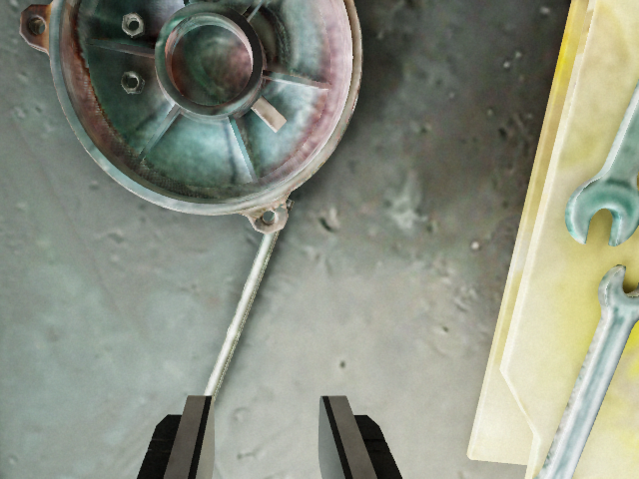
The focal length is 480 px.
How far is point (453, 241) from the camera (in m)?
0.21
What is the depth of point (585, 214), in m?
0.16
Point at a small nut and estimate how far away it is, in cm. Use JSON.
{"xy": [138, 32], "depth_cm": 18.3}
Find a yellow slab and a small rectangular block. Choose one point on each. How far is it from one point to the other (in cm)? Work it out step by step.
Yellow slab: at (534, 370), depth: about 17.2 cm
Small rectangular block: at (263, 107), depth: about 18.9 cm
Offset in the image plane: about 13.8 cm
Depth offset = 18.9 - 17.2 = 1.7 cm
Straight-line distance = sqrt(offset in the image plane^2 + depth offset^2) = sqrt(13.8^2 + 1.7^2) = 13.9 cm
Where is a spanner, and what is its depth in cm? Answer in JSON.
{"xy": [556, 463], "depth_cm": 17.4}
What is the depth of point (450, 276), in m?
0.22
